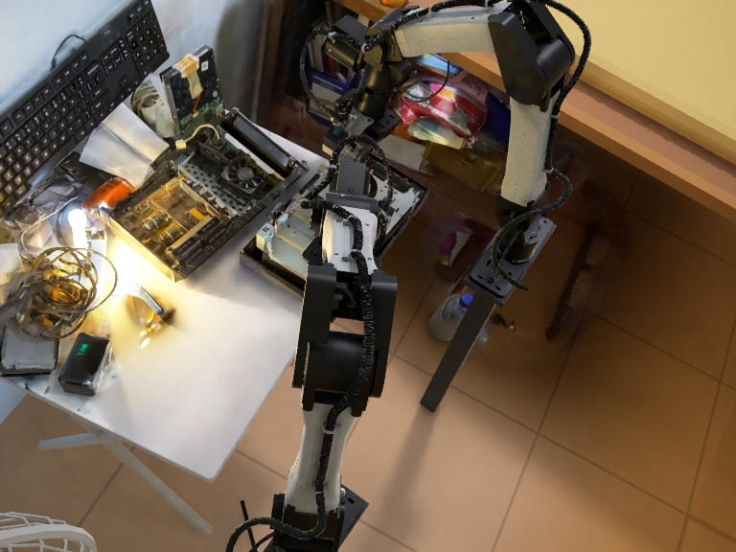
Give me the depth of the power bank at pixel (93,350). Answer in m.
1.12m
How far is the flat grey box at pixel (27,356) from me, looking through this camera, in m?
1.11m
How much distance separates the camera from the black keyboard at pixel (73,88), in m?
1.20m
Estimate how far from the lens pixel (165,190) is. Answer in m.
1.31m
I need to know: is pixel (10,194) over 2m from the camera? Return a boolean.
False
